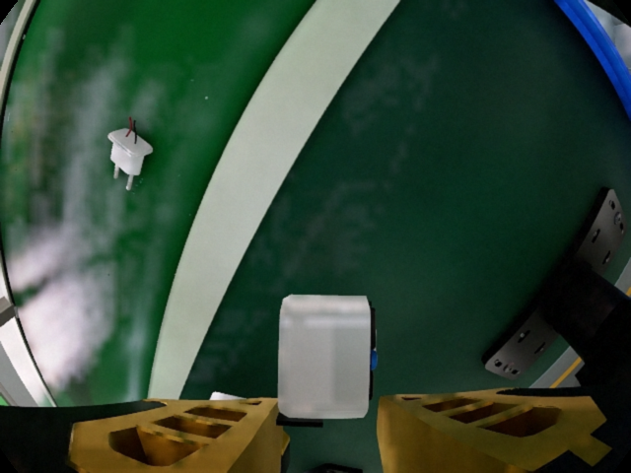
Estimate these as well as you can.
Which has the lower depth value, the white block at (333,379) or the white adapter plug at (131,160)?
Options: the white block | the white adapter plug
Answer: the white block
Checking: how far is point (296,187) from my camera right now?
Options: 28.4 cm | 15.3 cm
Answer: 15.3 cm
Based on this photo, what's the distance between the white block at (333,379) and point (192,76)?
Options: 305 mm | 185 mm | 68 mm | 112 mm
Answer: 185 mm
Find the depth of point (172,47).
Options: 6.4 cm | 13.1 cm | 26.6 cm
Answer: 13.1 cm
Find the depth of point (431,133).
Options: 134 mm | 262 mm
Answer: 134 mm
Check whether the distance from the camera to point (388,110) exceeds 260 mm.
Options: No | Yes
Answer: No
